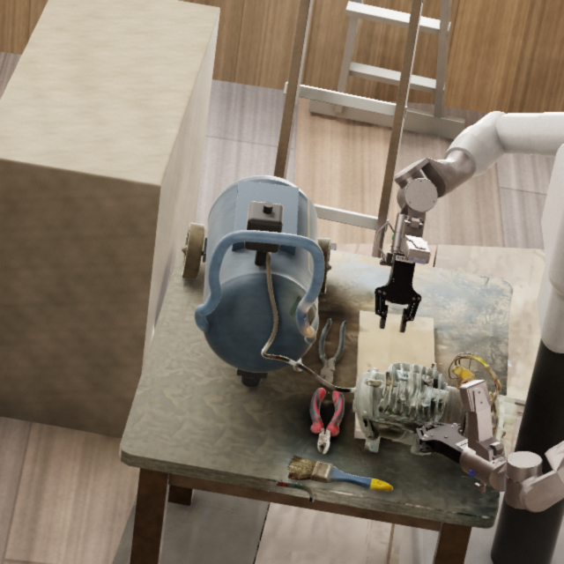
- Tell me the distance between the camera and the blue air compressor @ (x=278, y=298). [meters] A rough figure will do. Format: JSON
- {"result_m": 4.0}
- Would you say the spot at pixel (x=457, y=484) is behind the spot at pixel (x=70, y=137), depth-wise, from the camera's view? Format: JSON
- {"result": false}
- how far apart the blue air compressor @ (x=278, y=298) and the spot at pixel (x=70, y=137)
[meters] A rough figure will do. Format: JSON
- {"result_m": 1.0}
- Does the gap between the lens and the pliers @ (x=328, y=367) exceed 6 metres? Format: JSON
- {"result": false}
